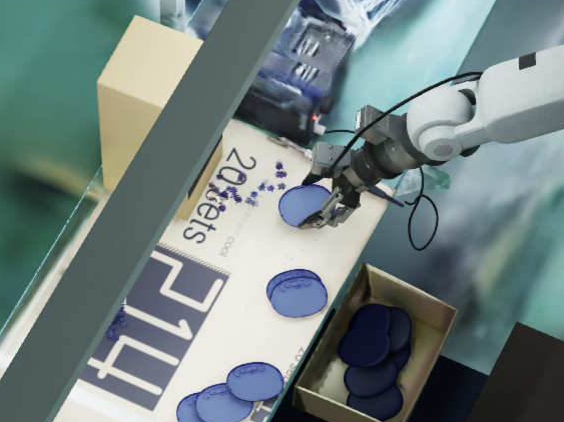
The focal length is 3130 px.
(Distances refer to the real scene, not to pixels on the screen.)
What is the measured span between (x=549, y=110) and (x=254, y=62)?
54.0 centimetres

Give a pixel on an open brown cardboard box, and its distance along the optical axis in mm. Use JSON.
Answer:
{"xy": [432, 318], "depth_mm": 4541}

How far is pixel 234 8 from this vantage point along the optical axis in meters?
3.868

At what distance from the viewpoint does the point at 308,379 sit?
450.5cm

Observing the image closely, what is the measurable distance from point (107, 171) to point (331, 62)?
391mm

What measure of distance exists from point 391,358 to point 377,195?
0.237 meters

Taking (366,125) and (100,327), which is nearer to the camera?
(100,327)

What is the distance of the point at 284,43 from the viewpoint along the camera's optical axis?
4.611 meters

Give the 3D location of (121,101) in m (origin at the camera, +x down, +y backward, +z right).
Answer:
(-0.151, -4.305, -0.220)

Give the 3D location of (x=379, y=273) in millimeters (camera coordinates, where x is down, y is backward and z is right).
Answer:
(91, -4525, 141)

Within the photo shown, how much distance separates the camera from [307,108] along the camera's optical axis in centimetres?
452.3

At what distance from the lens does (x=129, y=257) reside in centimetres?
368.6

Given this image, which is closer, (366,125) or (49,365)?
(49,365)

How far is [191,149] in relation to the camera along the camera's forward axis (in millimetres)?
3763

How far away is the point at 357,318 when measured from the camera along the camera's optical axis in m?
4.548

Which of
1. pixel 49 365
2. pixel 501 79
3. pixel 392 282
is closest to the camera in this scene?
pixel 49 365

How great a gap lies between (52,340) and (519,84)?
0.892 meters

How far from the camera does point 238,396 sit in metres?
4.352
